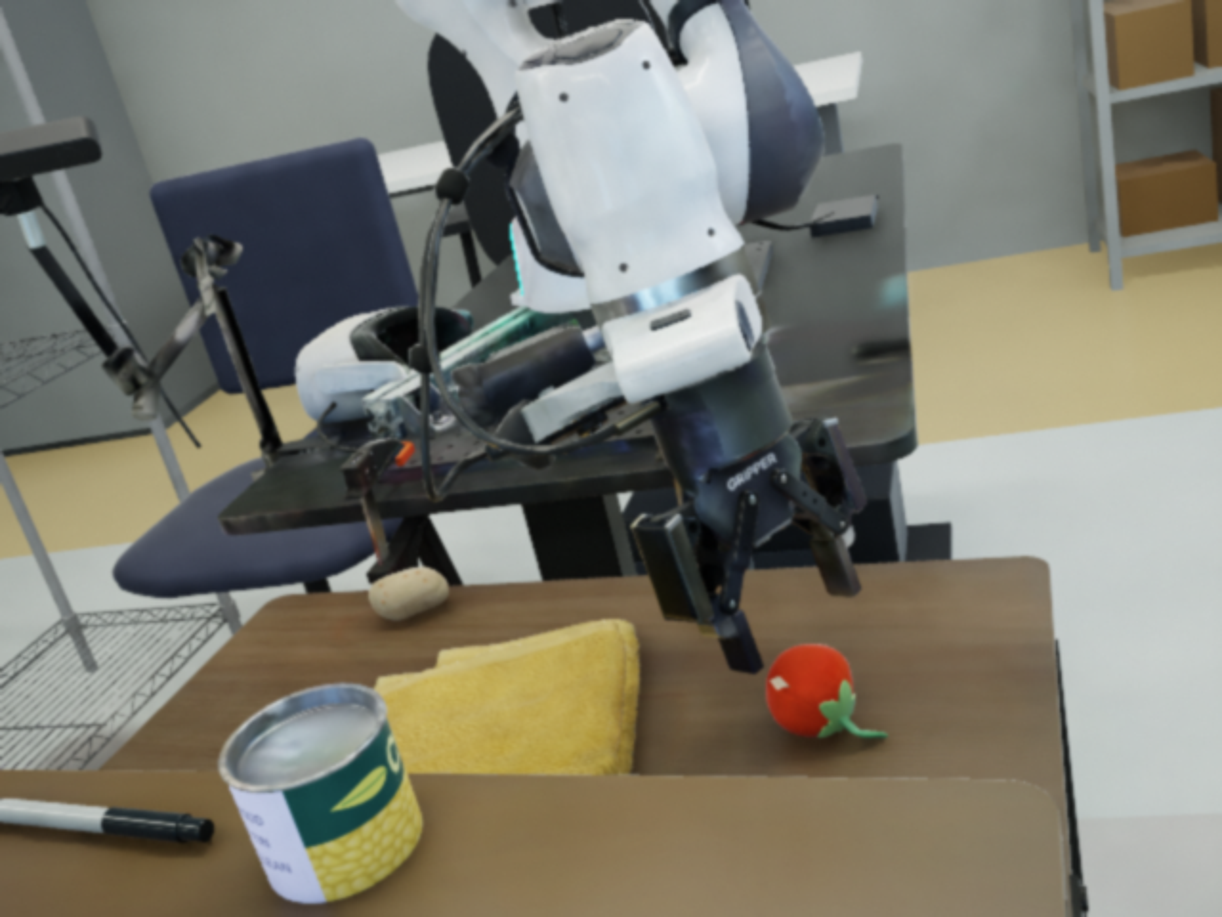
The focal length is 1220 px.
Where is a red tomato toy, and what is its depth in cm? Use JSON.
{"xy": [808, 709], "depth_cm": 67.4}
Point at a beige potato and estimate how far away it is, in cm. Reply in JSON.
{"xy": [419, 595], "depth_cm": 93.2}
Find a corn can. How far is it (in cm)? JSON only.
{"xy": [338, 772], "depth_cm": 44.6}
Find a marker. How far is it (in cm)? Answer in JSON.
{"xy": [27, 812], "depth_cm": 54.7}
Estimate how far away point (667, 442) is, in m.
0.651
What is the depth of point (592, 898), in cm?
43.3
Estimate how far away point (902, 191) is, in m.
1.634
